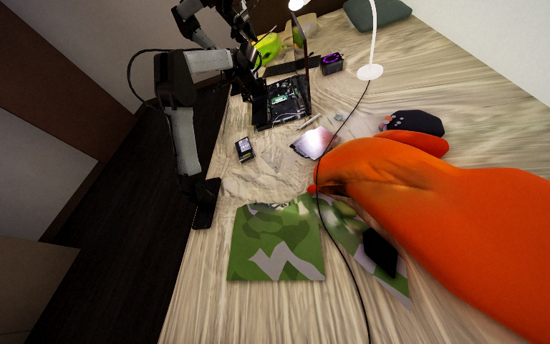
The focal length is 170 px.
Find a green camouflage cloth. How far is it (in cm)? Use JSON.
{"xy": [283, 241], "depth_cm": 47.6}
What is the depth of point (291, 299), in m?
0.401
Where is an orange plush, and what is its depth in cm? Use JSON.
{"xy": [505, 261], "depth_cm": 27.0}
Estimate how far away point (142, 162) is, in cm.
188.5
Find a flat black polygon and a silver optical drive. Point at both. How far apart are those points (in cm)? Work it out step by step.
Flat black polygon: at (388, 262), depth ≈ 36.2 cm
Silver optical drive: at (320, 141), depth ≈ 62.8 cm
Offset in the image plane ≈ 30.8 cm
Depth offset = 62.8 - 36.2 = 26.6 cm
Total distance = √(offset in the image plane² + depth offset²) = √(30.8² + 26.6²) = 40.7 cm
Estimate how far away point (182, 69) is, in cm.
42.7
